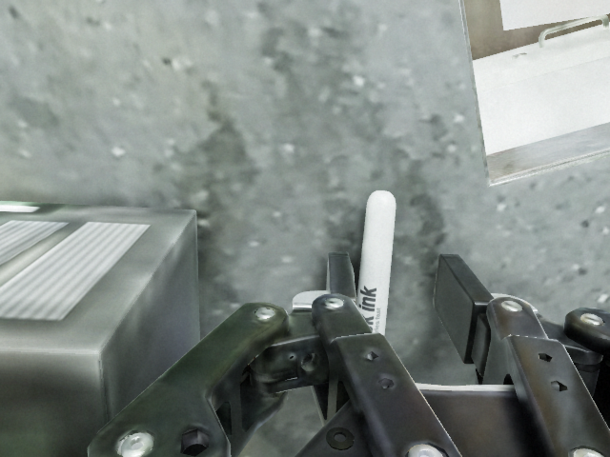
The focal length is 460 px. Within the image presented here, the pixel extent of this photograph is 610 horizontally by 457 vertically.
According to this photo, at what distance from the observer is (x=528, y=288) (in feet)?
0.59

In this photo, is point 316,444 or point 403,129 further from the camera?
point 403,129

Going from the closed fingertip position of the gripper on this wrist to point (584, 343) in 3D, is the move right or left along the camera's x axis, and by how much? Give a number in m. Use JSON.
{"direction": "right", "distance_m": 0.038}

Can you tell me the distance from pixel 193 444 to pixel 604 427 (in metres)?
0.07

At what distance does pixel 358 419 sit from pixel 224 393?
0.097ft

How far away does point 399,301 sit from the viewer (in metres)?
0.18

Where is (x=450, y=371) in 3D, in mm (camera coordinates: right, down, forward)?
(60, 59, 191)

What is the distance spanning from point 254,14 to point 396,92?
0.170 feet

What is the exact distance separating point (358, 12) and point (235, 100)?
0.05 meters

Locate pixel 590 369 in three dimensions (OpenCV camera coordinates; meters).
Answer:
(0.073, 0.036, 0.119)

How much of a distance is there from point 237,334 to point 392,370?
0.04 meters

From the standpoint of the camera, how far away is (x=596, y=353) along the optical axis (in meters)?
0.12

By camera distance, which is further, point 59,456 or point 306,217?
point 306,217

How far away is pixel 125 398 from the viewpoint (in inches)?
3.86

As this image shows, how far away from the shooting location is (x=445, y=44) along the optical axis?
14.9cm

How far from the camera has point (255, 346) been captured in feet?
0.36

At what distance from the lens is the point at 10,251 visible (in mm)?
121

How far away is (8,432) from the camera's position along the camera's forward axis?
0.09 metres

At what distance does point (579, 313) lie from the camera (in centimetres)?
12.2

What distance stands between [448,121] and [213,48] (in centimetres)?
8.1

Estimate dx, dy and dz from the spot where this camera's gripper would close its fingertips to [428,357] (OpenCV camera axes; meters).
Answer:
(0.018, 0.035, 0.017)

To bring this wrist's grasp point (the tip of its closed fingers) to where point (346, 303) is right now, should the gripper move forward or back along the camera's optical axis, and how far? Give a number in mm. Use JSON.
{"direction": "back", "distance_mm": 48}

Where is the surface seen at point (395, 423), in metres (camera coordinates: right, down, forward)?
(0.015, 0.033, 0.078)

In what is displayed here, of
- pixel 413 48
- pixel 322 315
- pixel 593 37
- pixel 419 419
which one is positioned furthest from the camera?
pixel 593 37

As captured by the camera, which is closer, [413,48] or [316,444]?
[316,444]

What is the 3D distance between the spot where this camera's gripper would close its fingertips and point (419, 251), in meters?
0.01

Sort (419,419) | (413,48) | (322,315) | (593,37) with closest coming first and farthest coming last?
1. (419,419)
2. (322,315)
3. (413,48)
4. (593,37)
